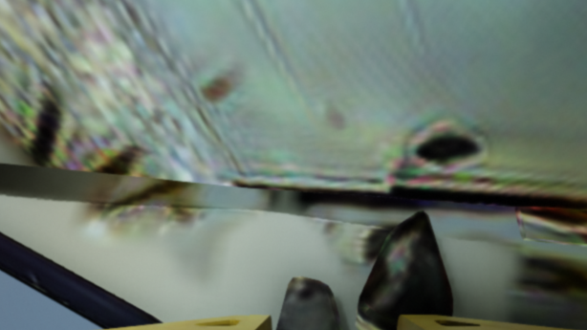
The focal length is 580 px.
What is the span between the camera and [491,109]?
82mm

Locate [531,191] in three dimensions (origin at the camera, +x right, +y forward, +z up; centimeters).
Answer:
(3.9, 9.4, -0.4)

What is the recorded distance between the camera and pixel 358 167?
97mm

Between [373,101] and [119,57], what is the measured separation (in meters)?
0.037

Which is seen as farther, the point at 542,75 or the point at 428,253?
the point at 428,253

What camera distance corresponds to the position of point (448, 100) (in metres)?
0.082

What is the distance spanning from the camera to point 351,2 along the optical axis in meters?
0.072

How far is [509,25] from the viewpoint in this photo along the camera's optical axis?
71mm

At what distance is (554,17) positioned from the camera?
0.228 feet

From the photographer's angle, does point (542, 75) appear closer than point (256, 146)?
Yes

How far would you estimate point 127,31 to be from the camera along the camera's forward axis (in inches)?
3.14

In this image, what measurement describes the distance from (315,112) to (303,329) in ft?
0.122

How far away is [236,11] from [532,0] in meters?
0.036

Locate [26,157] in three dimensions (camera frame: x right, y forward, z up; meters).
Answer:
(-0.048, 0.105, 0.001)

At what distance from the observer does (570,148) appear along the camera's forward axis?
0.281 feet

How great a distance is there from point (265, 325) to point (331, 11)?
0.046 m

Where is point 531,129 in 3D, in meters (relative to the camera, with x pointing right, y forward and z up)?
(0.035, 0.084, 0.005)

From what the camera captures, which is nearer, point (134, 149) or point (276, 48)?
point (276, 48)

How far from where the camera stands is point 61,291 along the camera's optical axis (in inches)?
3.89
